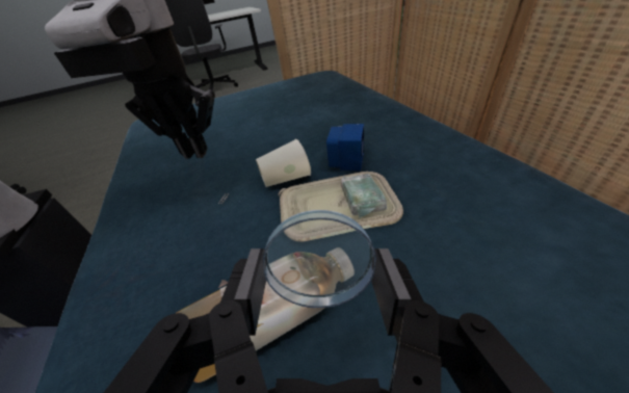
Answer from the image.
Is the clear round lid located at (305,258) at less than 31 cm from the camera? yes
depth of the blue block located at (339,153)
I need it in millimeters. 462
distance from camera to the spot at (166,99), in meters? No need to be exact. 0.35
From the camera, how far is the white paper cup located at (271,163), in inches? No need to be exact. 17
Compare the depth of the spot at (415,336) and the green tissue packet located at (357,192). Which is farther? green tissue packet located at (357,192)
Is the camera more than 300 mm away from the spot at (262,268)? no
